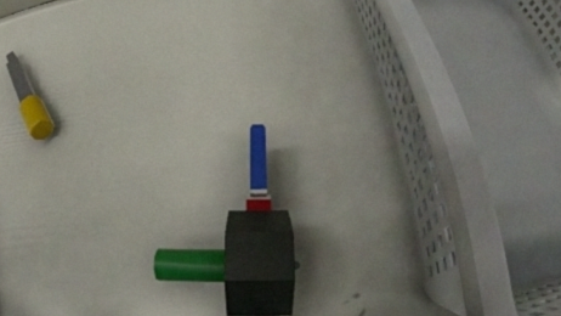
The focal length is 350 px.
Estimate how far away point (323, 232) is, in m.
0.189
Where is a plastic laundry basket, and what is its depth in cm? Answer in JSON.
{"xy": [519, 168], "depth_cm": 20.2}
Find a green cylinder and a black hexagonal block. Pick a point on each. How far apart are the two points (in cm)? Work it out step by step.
Green cylinder: pixel (180, 266), depth ~ 15.2 cm
Black hexagonal block: pixel (258, 257), depth ~ 13.6 cm
Offset in the image plane ~ 3.6 cm
Depth offset = 15.2 - 13.6 = 1.6 cm
Distance = sqrt(offset in the image plane**2 + depth offset**2) = sqrt(3.6**2 + 1.6**2) = 3.9 cm
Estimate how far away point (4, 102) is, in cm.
23.3
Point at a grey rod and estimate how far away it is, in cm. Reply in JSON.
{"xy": [37, 128], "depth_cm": 20.2}
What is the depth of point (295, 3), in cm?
26.8
